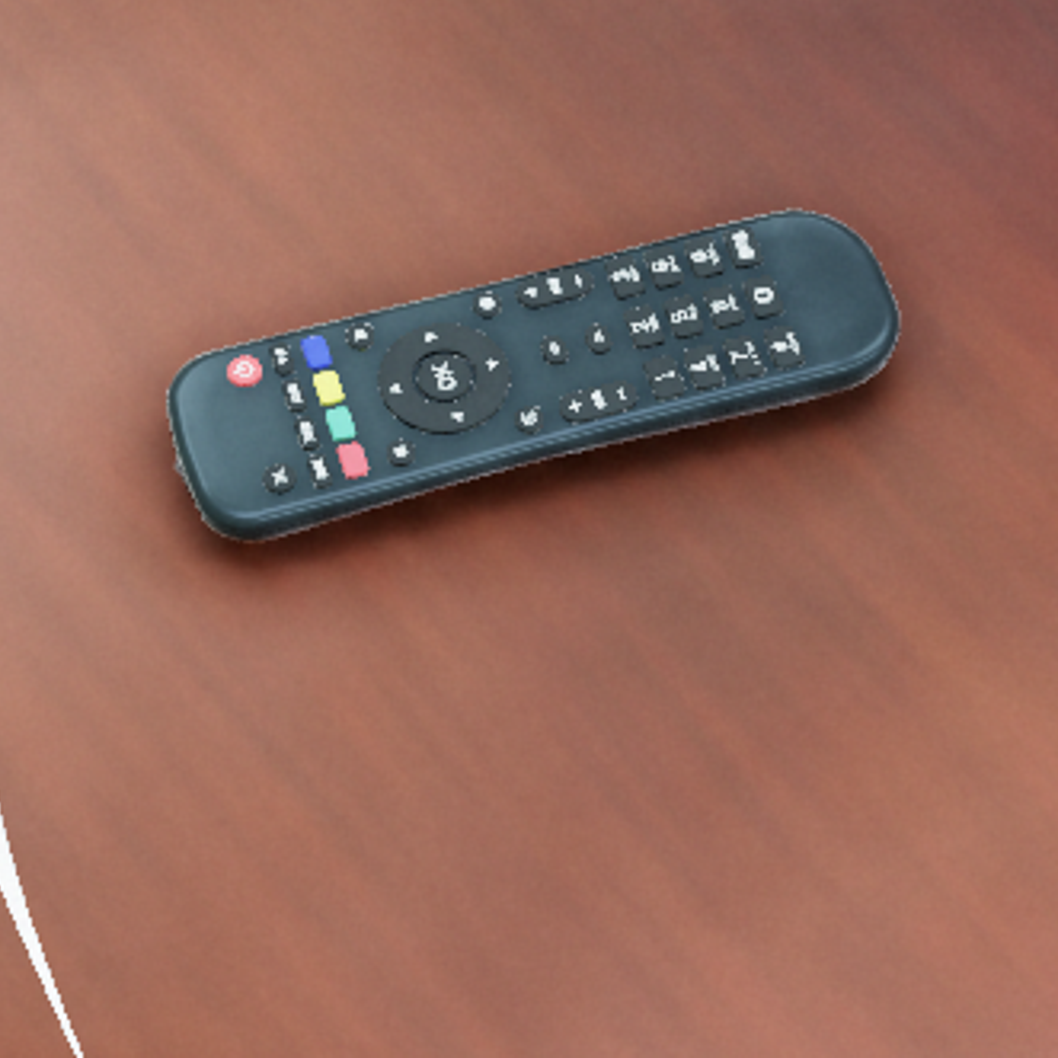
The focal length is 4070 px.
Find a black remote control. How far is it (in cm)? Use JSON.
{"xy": [605, 375], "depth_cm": 80.8}
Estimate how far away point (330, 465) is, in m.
0.792
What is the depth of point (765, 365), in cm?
81.2
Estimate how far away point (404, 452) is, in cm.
79.3
